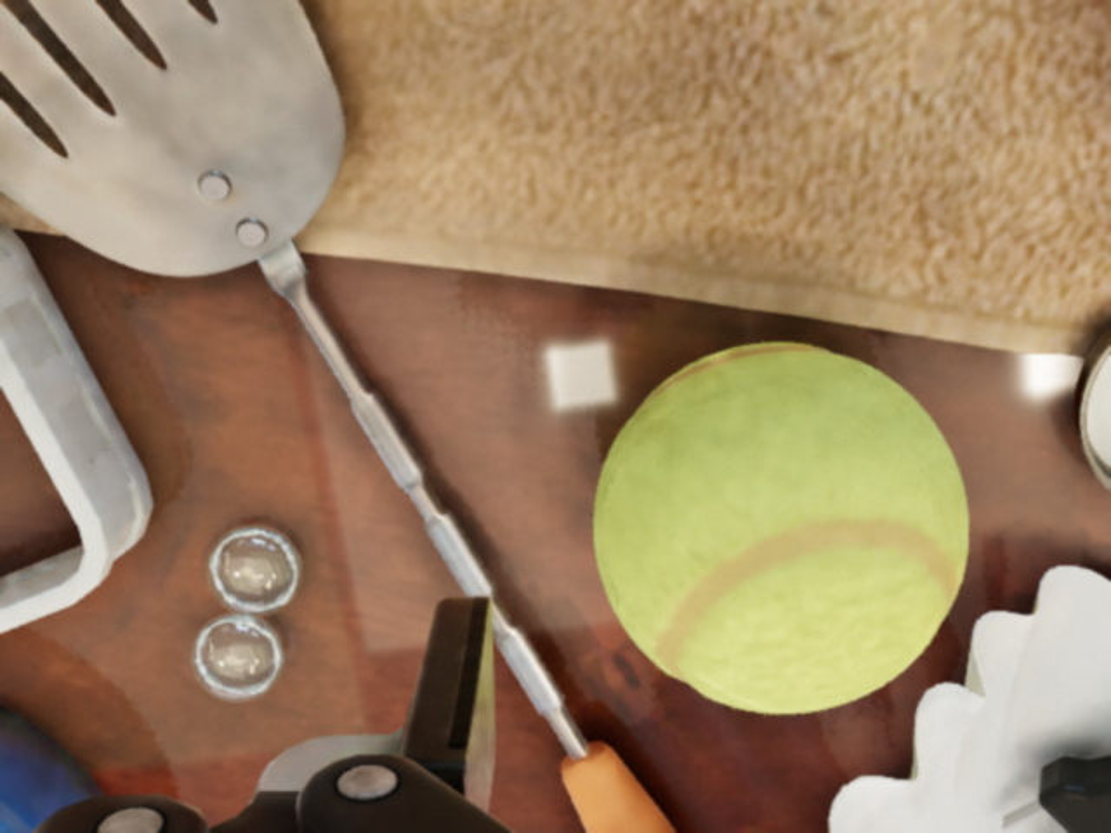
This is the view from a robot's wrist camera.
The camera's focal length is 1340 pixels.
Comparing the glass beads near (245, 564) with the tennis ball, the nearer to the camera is the tennis ball.
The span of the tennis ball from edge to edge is 6.1 centimeters.
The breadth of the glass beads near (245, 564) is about 1.8 centimeters.
